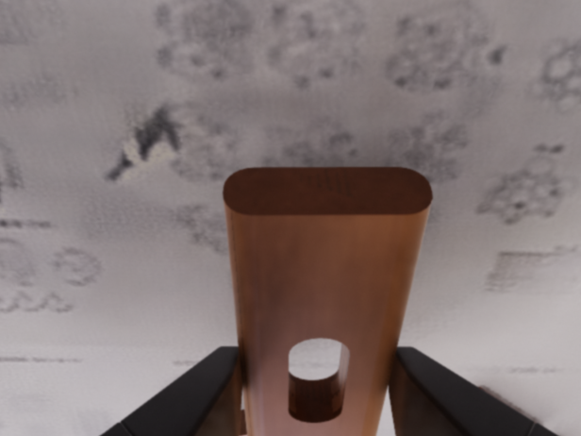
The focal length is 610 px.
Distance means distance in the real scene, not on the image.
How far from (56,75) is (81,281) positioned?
6.1cm

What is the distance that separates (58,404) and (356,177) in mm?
157

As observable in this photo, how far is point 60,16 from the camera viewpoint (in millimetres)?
102

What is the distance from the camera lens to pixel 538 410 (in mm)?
205

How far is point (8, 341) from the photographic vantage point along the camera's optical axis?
0.172 metres

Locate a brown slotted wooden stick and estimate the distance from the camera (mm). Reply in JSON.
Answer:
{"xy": [290, 253], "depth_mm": 86}

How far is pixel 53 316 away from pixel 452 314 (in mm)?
108

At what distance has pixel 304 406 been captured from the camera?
0.125m

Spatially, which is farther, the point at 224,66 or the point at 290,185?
the point at 224,66

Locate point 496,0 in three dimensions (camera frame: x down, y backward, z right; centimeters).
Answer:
(-3.6, -10.1, 3.4)

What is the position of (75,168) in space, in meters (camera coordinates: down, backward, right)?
(-0.010, -0.127, -0.045)

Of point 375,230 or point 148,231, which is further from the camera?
point 148,231

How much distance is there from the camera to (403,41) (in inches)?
4.18

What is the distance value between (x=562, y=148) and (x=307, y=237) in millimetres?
69

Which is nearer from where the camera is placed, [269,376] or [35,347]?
[269,376]

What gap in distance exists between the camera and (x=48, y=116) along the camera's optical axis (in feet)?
0.384

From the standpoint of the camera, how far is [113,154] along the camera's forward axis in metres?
0.124

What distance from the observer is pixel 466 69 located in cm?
11.0
